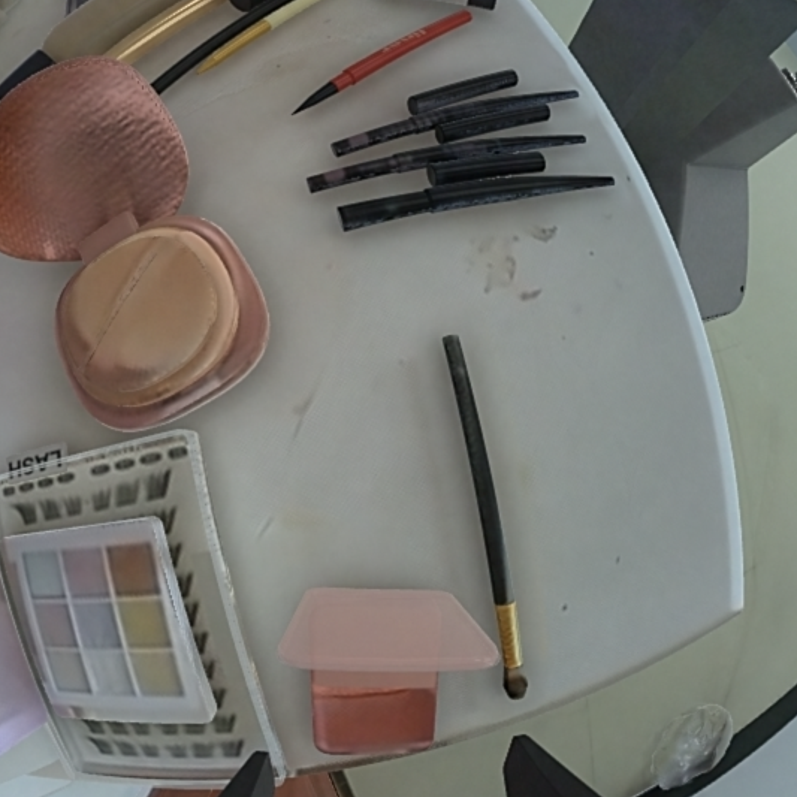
closer to TCP (the black eyeliner cap seen at [438, 99]/the small makeup palette seen at [72, 613]) = the small makeup palette
lateral correction for the black eyeliner seen at [417, 163] = 1.4 cm to the right
TCP delta to the pink blush compact seen at [386, 637] = 0.1 cm to the left, 2.8 cm up and 1.4 cm forward
forward gap from the fingertips along the approach axis to the spot at [138, 24] = 12.0 cm
